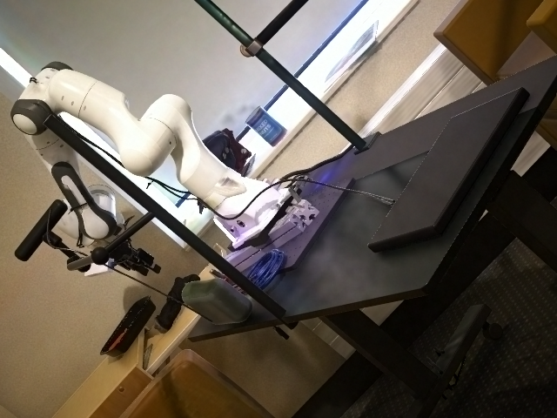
What's the 3D distance the grey-green rounded case at pixel [218, 297] to the thick black cable at pixel [296, 173]? Answer: 0.47 m
At what distance from the camera does the spot at pixel [332, 167] appear? Answer: 3.23 m
Say whether the thick black cable at pixel [296, 173] is located less than 2 m from the camera that shot this. (Y/N) Answer: N
